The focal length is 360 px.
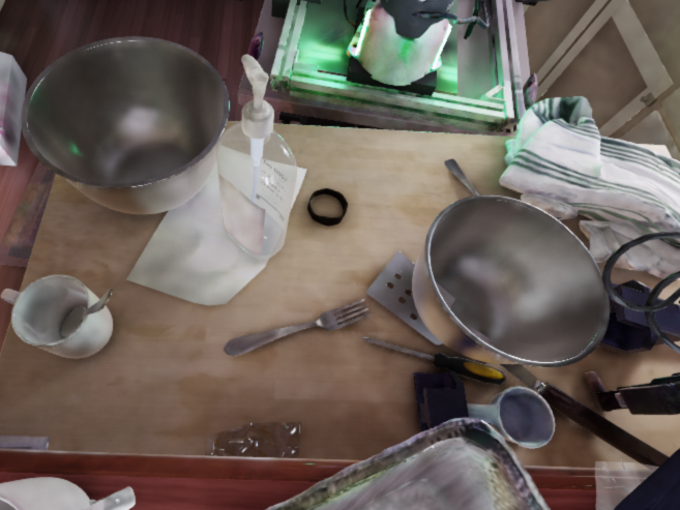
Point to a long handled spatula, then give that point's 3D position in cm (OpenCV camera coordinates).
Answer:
(553, 395), at (25.7, 18.6, 51.8)

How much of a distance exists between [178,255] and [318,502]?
385mm

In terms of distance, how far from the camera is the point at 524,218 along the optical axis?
53.7 centimetres

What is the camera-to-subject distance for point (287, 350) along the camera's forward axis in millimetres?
474

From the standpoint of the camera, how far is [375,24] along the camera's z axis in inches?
28.41

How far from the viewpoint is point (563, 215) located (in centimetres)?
64.9

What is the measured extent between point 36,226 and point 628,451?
1874mm

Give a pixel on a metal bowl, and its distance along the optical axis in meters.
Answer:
[111,100], 0.522 meters

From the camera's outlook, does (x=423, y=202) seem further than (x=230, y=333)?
Yes

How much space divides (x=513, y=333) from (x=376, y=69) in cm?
53.5

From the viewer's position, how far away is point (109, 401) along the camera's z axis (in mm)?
387

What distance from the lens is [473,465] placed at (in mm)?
273

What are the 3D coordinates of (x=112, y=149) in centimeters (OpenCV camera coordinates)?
(-37.4, -16.8, 53.8)

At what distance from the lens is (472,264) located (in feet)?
1.933

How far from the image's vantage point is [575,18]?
1666 millimetres

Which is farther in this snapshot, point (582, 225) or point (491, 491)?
point (582, 225)

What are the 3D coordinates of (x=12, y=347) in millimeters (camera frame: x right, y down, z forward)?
(-426, 120, 383)

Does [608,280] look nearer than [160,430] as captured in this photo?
Yes

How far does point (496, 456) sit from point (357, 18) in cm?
86.2

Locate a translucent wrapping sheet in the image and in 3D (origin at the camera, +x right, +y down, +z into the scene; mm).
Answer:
(621,480), at (217, 187, 334)
